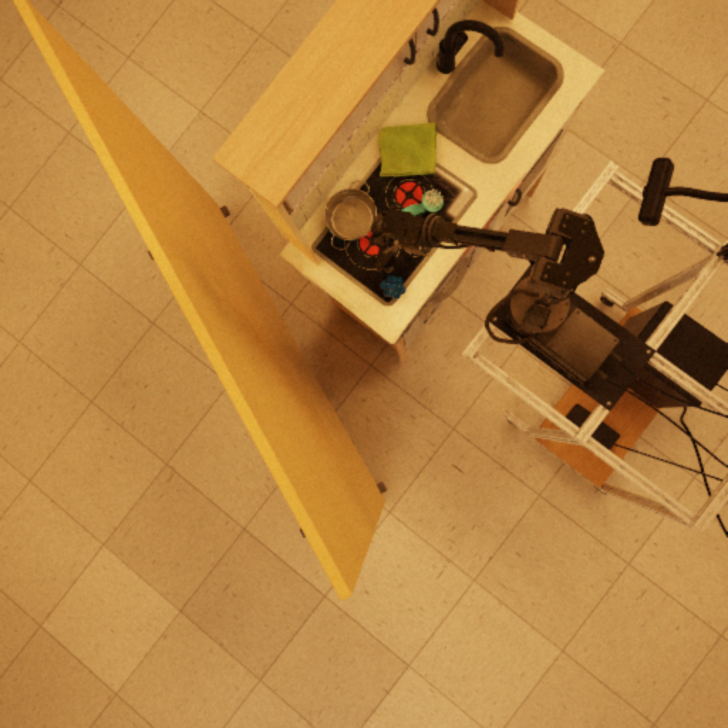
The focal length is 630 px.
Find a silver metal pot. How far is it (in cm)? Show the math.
Location: (346, 222)
Endpoints: (328, 228), (372, 200)
Size in pixels = √((372 − 328)² + (228 − 200)²) = 52 px
Physical size ≈ 9.8 cm
Distance from the camera = focal length × physical size / size in pixels = 630 × 9.8 / 52 = 118.7 cm
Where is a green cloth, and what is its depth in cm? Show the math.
Location: (407, 152)
Endpoints: (379, 151), (436, 148)
Size in pixels = √((436 − 379)² + (151 − 148)²) = 57 px
Physical size ≈ 10.8 cm
Distance from the camera = focal length × physical size / size in pixels = 630 × 10.8 / 57 = 119.4 cm
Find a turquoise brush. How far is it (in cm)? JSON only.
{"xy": [431, 199], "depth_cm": 118.1}
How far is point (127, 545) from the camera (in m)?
1.893
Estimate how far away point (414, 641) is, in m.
1.803
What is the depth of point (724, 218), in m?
1.830
